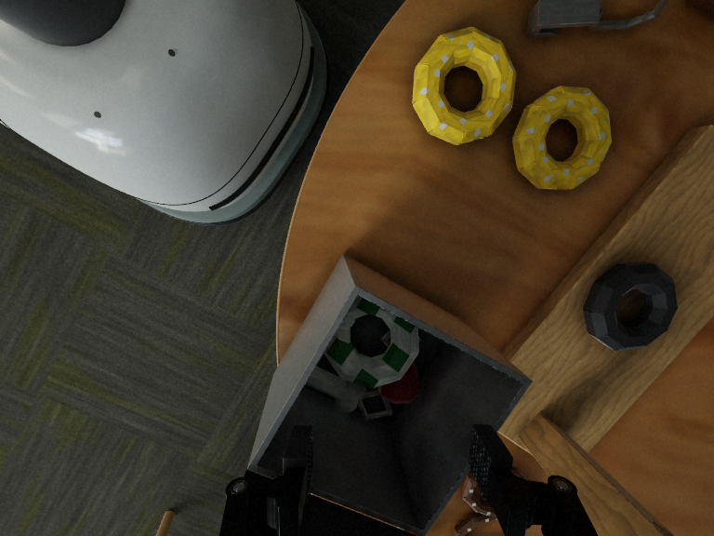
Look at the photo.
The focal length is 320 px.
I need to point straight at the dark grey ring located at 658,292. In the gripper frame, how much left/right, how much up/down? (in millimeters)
To line the gripper up with the dark grey ring located at 658,292 in its own frame, it should move 165 millimeters to the right and 43 millimeters up.
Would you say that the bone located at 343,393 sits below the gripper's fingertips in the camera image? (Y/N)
N.
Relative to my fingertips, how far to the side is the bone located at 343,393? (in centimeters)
Something like 2.2 centimeters to the left.
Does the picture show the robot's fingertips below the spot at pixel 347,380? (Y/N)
Y.
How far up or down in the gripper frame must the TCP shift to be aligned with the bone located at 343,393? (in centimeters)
The up/down move of the end effector in its own frame that lines it up with the bone located at 343,393 is 1.7 centimeters down.
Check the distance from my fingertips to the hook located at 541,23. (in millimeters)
The gap is 216 millimeters.
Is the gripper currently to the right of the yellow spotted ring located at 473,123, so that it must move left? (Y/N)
N
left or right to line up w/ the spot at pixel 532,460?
Easy: right.
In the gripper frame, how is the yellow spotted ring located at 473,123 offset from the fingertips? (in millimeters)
It's 48 millimeters to the right, 136 millimeters up and 72 millimeters forward in the gripper's frame.
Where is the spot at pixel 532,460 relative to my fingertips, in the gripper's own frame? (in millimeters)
The TCP reaches the spot at pixel 532,460 after a tool-frame translation of 116 millimeters to the right, 91 millimeters down and 100 millimeters forward.
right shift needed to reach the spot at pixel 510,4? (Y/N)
Y
